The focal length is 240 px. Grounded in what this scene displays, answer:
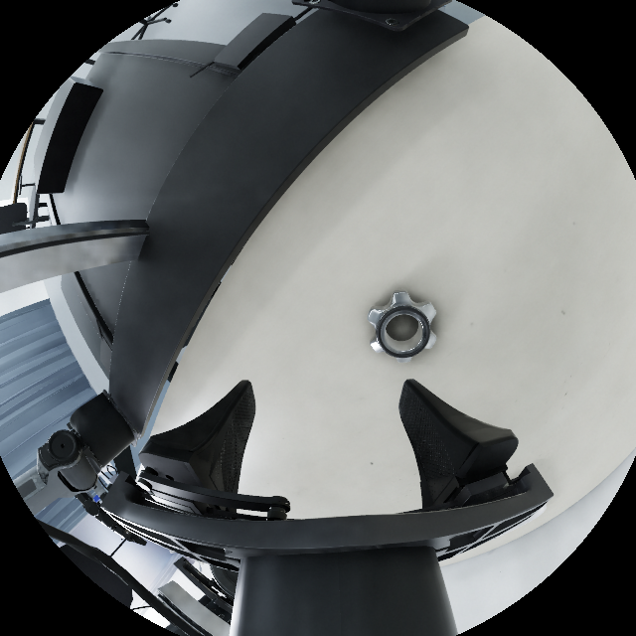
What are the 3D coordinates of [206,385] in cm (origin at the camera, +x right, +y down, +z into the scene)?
(-12.6, 7.6, 24.3)

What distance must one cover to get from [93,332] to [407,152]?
114.7 centimetres

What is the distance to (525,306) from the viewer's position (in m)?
0.136

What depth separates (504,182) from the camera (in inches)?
4.54

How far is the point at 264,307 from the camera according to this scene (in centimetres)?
19.3

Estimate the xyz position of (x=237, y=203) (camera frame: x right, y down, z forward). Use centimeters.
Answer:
(-5.4, -7.7, 14.1)

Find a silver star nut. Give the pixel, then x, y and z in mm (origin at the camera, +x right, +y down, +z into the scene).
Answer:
(379,314), at (41, -2, 158)

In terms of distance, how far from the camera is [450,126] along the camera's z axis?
114 mm

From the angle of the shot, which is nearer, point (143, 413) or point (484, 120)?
point (484, 120)

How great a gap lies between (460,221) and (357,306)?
9.9cm

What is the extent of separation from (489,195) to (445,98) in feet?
0.272

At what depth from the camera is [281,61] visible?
99mm

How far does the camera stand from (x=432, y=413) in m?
0.089

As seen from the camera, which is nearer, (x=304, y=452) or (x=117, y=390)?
(x=304, y=452)

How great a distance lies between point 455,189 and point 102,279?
0.424 metres

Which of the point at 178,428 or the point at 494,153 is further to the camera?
the point at 494,153

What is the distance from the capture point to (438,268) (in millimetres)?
149

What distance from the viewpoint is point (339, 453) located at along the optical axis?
222mm
